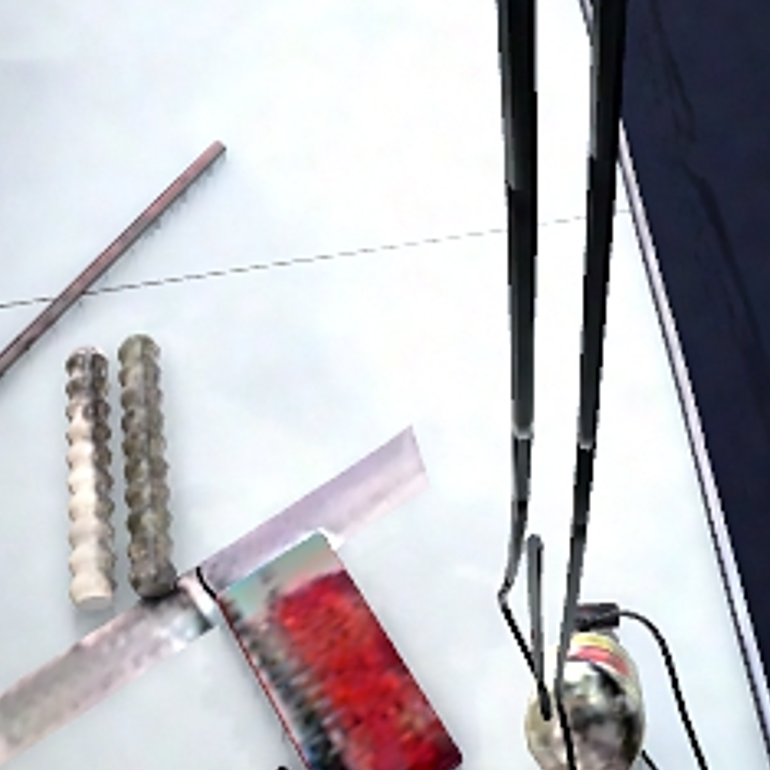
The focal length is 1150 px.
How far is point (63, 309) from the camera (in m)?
1.085
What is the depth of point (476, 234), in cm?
112.7
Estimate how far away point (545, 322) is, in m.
1.067
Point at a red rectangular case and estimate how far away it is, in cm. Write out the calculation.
Pixel: (345, 748)
Edges: (279, 720), (396, 647)
Apparent size = √((396 − 279)² + (720 − 647)²) = 138 px
Physical size ≈ 9.9 cm
Depth = focal length × physical size / apparent size = 1150 × 9.9 / 138 = 82.5 cm
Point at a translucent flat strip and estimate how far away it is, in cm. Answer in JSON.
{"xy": [1, 715], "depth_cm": 88.3}
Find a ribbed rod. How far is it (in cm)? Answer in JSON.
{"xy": [149, 443], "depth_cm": 97.6}
